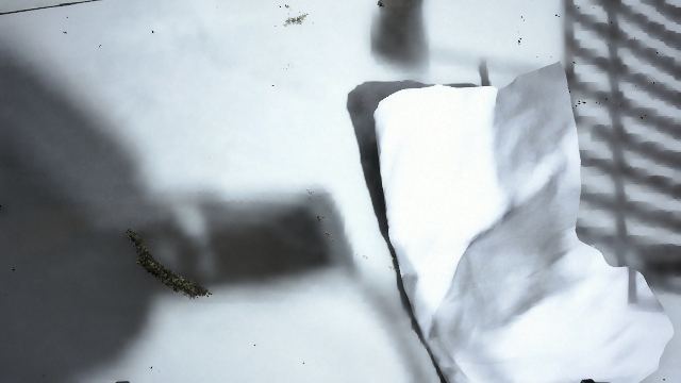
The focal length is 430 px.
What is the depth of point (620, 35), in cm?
20.5
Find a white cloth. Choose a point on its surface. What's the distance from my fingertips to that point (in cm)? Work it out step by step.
Where the fingertips would meet: pixel (352, 359), depth ~ 10.0 cm
White cloth: pixel (454, 183), depth ~ 17.8 cm
Forward = object depth - fingertip depth = 17.8 - 10.0 = 7.8 cm
Right of the fingertips ~ 4.4 cm
Down from the fingertips ~ -4.2 cm
Total distance = sqrt(forward**2 + right**2 + down**2) = sqrt(7.8**2 + 4.4**2 + (-4.2)**2) = 9.9 cm
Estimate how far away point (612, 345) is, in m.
0.166
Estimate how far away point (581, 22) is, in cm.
20.5
